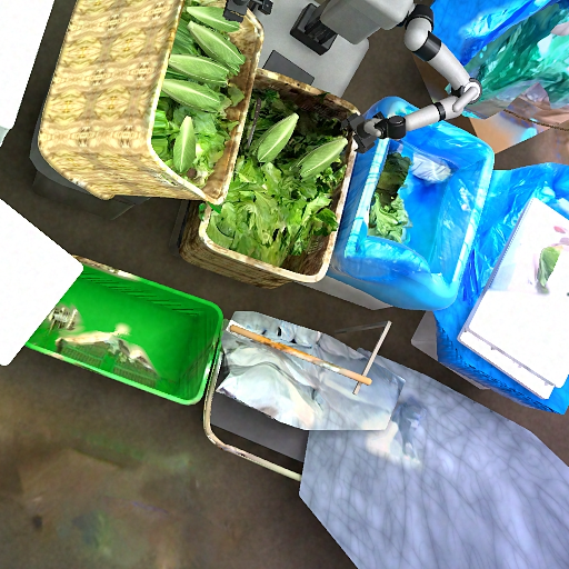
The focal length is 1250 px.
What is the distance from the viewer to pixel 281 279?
4509 mm

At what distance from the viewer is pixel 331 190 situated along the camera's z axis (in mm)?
4491

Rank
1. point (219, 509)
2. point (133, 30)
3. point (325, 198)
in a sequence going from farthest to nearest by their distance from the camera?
point (219, 509) → point (325, 198) → point (133, 30)

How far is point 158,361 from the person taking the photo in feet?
15.731

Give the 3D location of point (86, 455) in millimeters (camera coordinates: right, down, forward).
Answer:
(-740, 637, 4672)

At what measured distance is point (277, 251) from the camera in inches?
176.98

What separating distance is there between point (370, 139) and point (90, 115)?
0.959 meters

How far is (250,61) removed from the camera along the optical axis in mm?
4308

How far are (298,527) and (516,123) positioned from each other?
1872mm

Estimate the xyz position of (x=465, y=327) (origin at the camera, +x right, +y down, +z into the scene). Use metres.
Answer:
(0.653, 0.155, 4.527)

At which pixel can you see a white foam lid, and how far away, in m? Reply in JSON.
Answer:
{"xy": [546, 388], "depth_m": 4.625}

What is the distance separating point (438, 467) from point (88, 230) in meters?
1.605

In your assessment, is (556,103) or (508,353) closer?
(508,353)

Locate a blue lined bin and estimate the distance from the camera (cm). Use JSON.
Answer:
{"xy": [441, 247], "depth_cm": 452.0}

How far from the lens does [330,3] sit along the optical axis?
4.382m

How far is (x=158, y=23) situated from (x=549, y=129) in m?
2.190

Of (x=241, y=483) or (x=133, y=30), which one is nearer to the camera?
(x=133, y=30)

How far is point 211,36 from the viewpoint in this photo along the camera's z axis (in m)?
4.131

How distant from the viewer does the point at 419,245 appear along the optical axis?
4629 millimetres
